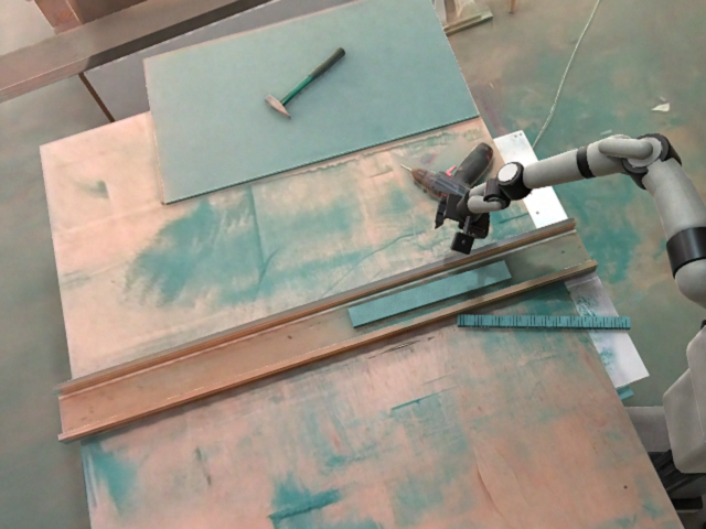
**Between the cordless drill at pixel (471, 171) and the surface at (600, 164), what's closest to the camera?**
surface at (600, 164)

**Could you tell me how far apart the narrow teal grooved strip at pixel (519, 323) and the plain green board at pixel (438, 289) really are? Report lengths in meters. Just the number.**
0.21

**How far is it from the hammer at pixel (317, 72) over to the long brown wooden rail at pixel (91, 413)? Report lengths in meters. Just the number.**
1.11

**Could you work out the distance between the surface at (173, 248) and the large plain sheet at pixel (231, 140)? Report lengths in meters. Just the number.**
0.35

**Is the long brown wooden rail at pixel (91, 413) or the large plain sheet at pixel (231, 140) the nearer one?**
long brown wooden rail

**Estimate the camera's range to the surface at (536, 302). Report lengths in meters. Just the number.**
1.75

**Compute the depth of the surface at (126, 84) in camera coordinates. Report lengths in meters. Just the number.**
2.86

